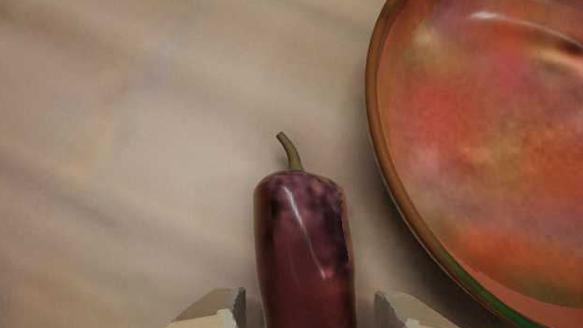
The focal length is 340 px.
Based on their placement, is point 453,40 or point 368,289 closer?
point 368,289

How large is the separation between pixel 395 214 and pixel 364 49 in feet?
0.327

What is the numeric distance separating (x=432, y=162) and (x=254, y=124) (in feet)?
0.316

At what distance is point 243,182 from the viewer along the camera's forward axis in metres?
0.178

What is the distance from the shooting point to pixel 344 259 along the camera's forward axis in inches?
5.45

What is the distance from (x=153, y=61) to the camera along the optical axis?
195 millimetres

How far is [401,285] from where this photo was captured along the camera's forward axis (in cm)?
16.9

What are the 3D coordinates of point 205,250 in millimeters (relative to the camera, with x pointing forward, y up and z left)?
(167, -42, 41)

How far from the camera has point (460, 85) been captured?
194mm

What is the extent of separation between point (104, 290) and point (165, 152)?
0.231 ft

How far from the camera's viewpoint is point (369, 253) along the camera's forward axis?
0.172m

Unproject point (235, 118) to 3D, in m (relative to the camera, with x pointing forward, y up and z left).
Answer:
(0.188, 0.025, 0.030)

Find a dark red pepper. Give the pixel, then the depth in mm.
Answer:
[314,301], 128 mm

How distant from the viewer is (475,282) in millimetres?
123

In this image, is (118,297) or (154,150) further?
(154,150)

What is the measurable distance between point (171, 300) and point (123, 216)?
0.155ft

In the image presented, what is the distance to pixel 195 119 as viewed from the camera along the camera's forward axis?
18.7 centimetres

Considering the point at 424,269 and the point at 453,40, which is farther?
the point at 453,40
